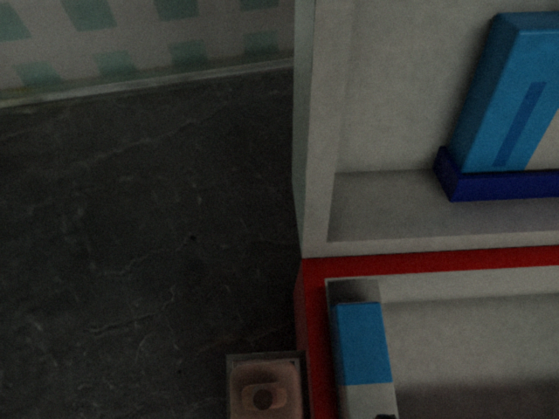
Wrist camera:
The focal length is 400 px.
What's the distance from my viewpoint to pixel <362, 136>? About 0.181 m.
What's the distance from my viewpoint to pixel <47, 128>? About 0.286 m.
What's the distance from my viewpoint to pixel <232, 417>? About 0.145 m.
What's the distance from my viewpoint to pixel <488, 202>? About 0.180 m.
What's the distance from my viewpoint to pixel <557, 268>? About 0.173 m.
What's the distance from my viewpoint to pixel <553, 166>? About 0.177 m.
